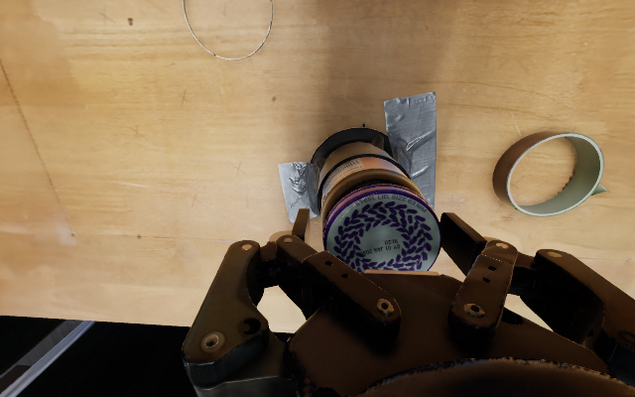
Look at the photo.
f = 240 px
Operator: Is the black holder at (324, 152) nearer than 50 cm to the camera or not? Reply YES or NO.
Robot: YES
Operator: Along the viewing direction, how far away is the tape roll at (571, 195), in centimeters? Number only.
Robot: 24.1
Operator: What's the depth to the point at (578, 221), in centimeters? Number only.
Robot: 26.6
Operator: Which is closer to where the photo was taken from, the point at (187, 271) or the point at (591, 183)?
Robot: point at (591, 183)
